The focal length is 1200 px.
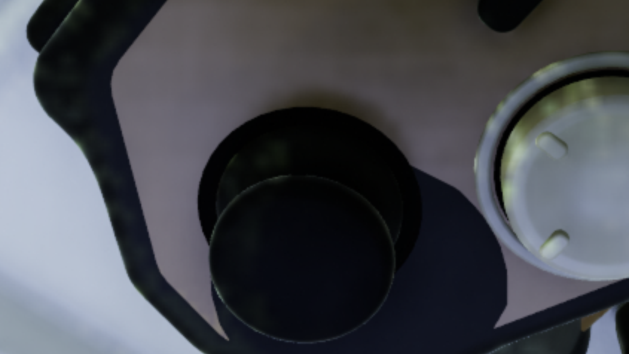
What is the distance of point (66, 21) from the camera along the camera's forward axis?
0.407ft

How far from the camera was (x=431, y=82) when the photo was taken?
12.0 centimetres

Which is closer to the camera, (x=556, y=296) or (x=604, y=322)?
(x=556, y=296)

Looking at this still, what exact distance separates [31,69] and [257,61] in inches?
2.33

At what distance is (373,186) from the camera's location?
123 mm

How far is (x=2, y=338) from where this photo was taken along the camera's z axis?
0.605ft

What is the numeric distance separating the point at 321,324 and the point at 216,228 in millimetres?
14

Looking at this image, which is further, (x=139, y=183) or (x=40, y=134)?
(x=40, y=134)

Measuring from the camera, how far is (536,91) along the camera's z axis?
12.0 centimetres

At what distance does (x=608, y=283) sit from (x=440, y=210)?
2.0 cm

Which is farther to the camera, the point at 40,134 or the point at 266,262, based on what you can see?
the point at 40,134

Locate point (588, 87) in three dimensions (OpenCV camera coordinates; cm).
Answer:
(2.7, -0.9, 11.7)

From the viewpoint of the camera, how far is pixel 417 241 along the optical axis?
129 millimetres

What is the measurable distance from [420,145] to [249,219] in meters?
0.02

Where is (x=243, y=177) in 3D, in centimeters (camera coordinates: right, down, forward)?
(-0.7, 0.0, 12.4)

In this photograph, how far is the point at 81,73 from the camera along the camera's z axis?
123mm

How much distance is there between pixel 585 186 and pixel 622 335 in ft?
0.21

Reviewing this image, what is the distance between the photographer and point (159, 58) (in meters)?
0.12

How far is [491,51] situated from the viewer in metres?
0.12

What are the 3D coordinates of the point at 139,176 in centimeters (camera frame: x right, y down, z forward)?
(-1.9, 0.0, 12.7)
